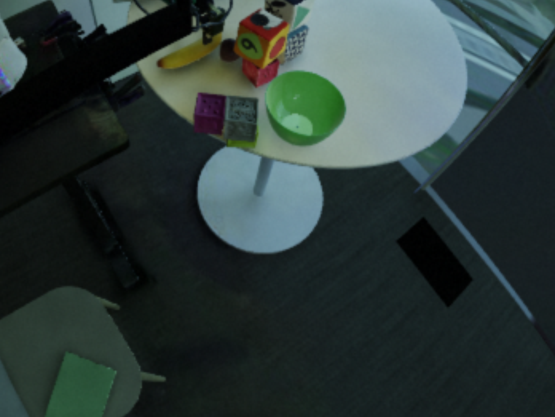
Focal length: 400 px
For my lab report, what is the width of the green bowl at x=314, y=115?
15.0cm

Say which is nearer to the lens: the green rectangular slab at x=72, y=392 or the multicolored toy cube at x=260, y=32.
the multicolored toy cube

